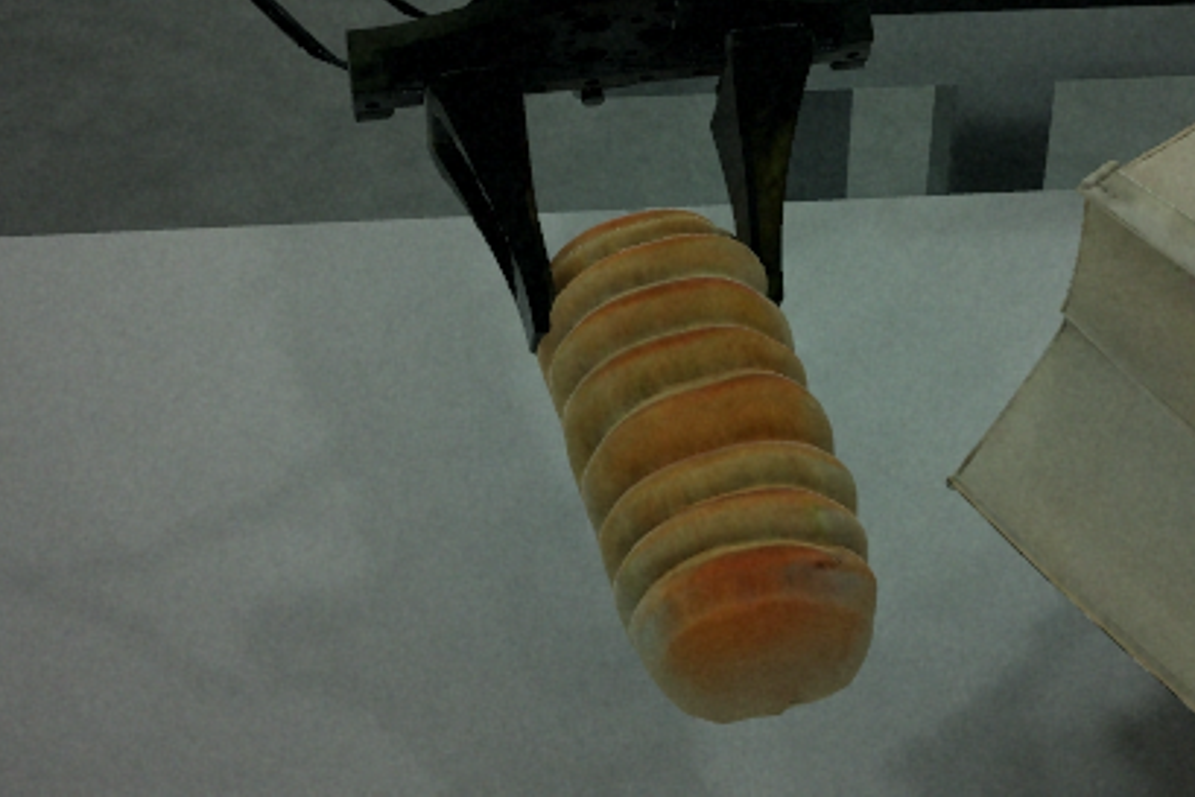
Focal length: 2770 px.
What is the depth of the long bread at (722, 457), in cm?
69.8
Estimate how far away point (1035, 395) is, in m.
0.764
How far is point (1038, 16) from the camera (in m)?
1.053
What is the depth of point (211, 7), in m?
2.523
